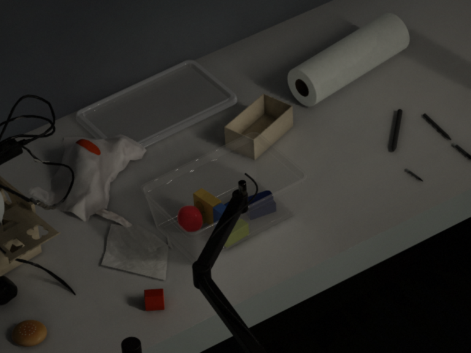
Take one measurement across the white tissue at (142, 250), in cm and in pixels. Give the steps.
True size ≈ 14.2 cm
Edges: (106, 241), (167, 256)
Size in the image = √((167 - 106)² + (256 - 241)²) = 63 px
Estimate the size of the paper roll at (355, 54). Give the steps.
True size ≈ 32.6 cm
Edges: (292, 93), (405, 25)
Size in the image = √((405 - 292)² + (93 - 25)²) = 132 px
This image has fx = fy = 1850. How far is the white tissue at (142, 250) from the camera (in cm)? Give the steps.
Distance from the camera = focal length × true size / size in the image = 1850 × 14.2 / 63 = 417.0 cm
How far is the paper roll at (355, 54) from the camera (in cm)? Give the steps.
Distance from the camera = focal length × true size / size in the image = 1850 × 32.6 / 132 = 456.9 cm
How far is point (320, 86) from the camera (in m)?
4.263
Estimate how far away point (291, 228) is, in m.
4.003
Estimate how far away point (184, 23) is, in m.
4.406
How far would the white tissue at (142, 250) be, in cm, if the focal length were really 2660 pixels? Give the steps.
Distance from the camera = focal length × true size / size in the image = 2660 × 14.2 / 63 = 599.6 cm
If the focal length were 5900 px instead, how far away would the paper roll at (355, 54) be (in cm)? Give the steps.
Distance from the camera = focal length × true size / size in the image = 5900 × 32.6 / 132 = 1457.1 cm
